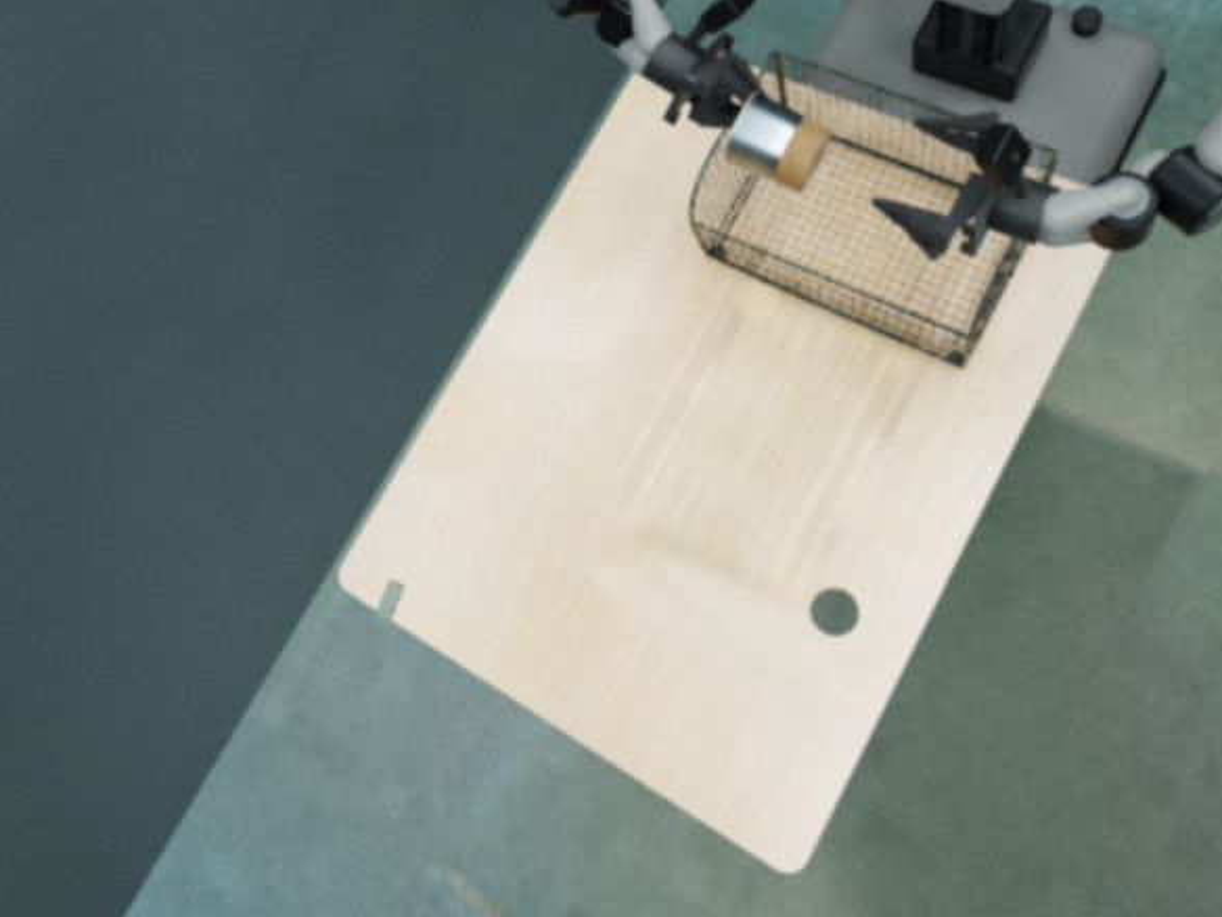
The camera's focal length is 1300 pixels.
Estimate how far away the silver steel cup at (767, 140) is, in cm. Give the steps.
Physical size ≈ 9.3 cm
Edge pixels: (734, 124), (818, 165)
Size in pixels = √((818 - 734)² + (165 - 124)²) = 93 px
Depth = focal length × physical size / size in pixels = 1300 × 9.3 / 93 = 130.0 cm
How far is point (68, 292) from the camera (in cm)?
254.1
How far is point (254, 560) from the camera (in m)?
2.221
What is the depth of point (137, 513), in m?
2.319
